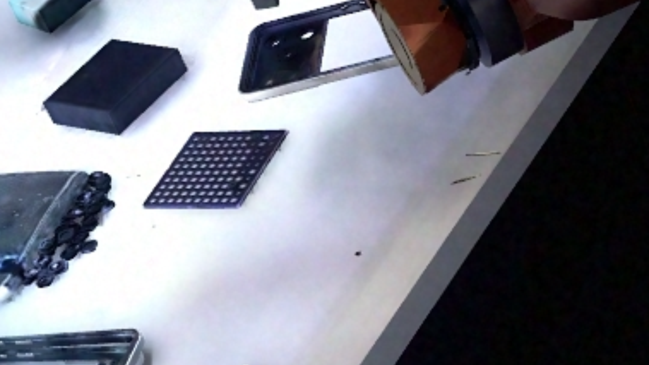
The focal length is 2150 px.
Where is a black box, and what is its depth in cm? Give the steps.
Position in the image: (101, 81)
Edge pixels: (72, 126), (159, 46)
Size in pixels = √((159 - 72)² + (126 - 46)²) = 118 px
Real size ≈ 8.7 cm
Distance = focal length × real size / size in pixels = 2150 × 8.7 / 118 = 158.5 cm
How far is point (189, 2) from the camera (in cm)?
167.1
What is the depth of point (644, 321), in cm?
234.6
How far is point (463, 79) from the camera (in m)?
1.44
